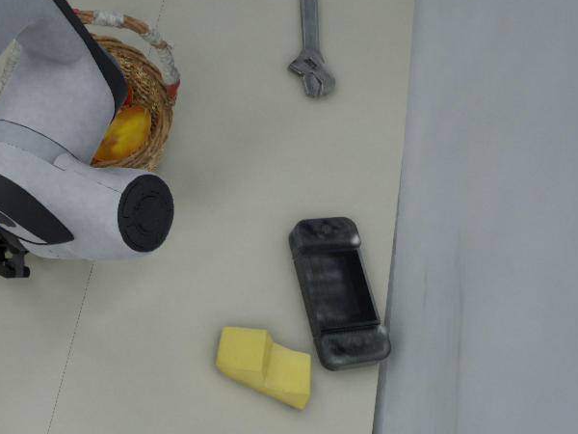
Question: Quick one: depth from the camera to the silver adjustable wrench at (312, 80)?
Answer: 129.9cm, roughly.

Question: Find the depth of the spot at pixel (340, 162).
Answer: 125.9cm or so.

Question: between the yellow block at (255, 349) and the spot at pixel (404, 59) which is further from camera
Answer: The spot at pixel (404, 59) sits farther back.

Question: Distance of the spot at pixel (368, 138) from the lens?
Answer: About 129.8cm.

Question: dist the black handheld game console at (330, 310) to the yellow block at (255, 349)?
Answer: I'd say 12.0cm.

